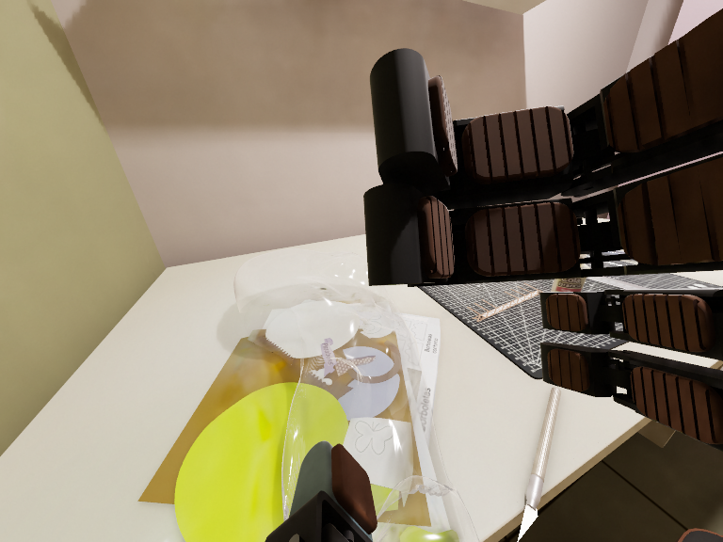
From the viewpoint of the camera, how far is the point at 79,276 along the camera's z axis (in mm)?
376

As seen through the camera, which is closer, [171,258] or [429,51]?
[171,258]

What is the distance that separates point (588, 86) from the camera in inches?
44.39

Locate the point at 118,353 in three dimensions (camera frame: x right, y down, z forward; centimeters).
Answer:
(-35.1, 11.9, 34.1)

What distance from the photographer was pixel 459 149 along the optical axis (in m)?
0.064

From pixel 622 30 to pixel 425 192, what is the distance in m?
1.918

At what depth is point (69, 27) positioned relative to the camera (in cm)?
48.2

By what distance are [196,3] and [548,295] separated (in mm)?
888

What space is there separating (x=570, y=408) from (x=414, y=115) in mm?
309

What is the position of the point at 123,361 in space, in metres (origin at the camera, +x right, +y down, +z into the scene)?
(-0.326, 0.124, 0.324)

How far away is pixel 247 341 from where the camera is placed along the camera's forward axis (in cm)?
34.6

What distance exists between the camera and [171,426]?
23.4 centimetres

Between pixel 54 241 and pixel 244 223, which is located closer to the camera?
pixel 54 241

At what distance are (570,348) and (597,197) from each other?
88 millimetres

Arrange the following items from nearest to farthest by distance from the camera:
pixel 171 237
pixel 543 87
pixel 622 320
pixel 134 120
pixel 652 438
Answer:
pixel 622 320, pixel 134 120, pixel 171 237, pixel 652 438, pixel 543 87

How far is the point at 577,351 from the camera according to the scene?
111mm

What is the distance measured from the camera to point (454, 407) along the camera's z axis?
234 millimetres
